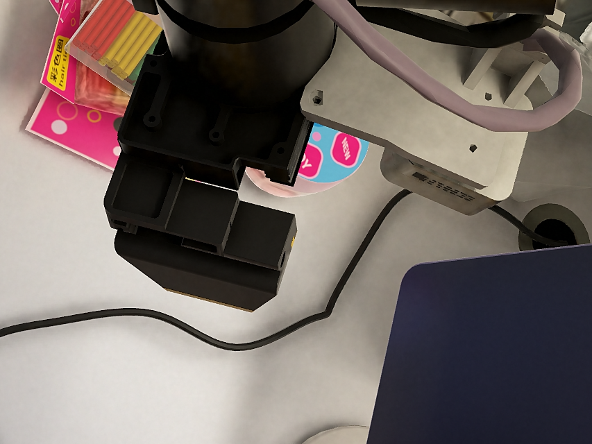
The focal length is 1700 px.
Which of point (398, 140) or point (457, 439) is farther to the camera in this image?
point (457, 439)

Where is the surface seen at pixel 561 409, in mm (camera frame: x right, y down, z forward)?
(125, 88, 797)

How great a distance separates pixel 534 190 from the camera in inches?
41.66

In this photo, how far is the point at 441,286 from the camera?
88.3cm

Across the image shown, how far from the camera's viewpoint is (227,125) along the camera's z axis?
22.55 inches

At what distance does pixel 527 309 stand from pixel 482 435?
0.215 feet

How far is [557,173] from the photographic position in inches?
40.55

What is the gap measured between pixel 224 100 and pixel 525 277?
12.47 inches

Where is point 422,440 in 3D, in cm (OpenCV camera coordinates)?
(6.3, 10.9, 85.0)

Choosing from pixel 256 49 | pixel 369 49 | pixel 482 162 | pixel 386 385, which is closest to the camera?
pixel 369 49

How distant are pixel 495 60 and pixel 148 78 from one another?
0.118m

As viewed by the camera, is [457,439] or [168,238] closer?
[168,238]

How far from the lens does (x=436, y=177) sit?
0.572m

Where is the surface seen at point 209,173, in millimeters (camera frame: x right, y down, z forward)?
(-29, -16, 571)

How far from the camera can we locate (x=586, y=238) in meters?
1.095

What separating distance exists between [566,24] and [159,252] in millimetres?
396

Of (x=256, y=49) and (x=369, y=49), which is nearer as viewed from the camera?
(x=369, y=49)

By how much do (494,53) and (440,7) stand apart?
0.069 metres

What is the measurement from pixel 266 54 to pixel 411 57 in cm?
5.7

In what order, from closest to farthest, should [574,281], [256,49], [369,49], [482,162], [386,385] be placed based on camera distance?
[369,49] < [256,49] < [482,162] < [574,281] < [386,385]

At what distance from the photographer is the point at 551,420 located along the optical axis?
0.799 metres

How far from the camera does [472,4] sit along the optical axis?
1.619ft

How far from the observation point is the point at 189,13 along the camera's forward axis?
51.7 centimetres
